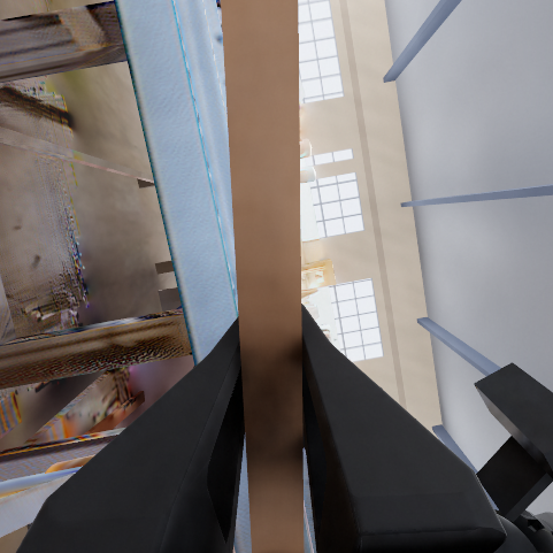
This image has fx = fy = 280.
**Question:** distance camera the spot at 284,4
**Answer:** About 5.6 centimetres

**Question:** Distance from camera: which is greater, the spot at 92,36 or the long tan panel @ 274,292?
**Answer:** The spot at 92,36

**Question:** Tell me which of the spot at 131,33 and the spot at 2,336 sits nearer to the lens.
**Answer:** The spot at 131,33

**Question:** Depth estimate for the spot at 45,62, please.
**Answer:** About 50.1 centimetres

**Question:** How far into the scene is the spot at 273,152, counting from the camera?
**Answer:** About 6.7 centimetres

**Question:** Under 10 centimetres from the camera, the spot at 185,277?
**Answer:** No

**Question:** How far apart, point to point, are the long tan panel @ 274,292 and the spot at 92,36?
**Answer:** About 69.4 centimetres

